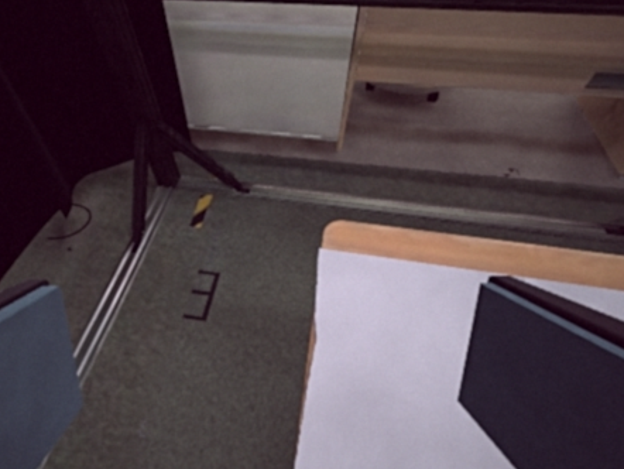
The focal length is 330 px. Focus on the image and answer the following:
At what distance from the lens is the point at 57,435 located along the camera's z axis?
0.052 meters

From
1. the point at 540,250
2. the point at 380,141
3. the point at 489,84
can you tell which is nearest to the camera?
the point at 540,250

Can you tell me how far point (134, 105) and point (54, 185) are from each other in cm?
47.1

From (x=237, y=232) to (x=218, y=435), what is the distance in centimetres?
72.9

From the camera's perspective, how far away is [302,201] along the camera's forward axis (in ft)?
4.595

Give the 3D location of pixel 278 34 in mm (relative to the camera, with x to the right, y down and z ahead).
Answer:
(-143, -720, 1254)

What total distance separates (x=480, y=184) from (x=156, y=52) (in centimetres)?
143.0

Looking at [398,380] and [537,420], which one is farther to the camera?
[398,380]

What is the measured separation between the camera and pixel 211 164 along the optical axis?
1.296 m

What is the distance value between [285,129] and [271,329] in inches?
35.87

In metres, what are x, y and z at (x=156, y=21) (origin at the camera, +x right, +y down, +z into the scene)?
(-0.567, -0.747, 1.149)

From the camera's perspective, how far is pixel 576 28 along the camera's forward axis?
1.247 meters

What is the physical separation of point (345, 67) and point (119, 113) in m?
0.914

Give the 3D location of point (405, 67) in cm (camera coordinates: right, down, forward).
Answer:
(32.4, -61.7, 136.0)

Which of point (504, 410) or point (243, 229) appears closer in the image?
point (504, 410)

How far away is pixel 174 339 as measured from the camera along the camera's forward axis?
38.90 inches

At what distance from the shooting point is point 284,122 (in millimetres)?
1491

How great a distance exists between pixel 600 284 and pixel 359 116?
150.7 cm

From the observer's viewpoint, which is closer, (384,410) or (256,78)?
(384,410)

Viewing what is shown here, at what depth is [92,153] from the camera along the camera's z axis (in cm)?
131.3

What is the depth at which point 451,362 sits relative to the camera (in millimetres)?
399

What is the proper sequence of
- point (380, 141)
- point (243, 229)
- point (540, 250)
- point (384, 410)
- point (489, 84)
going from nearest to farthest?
1. point (384, 410)
2. point (540, 250)
3. point (243, 229)
4. point (489, 84)
5. point (380, 141)

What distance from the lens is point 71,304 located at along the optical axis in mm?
1021
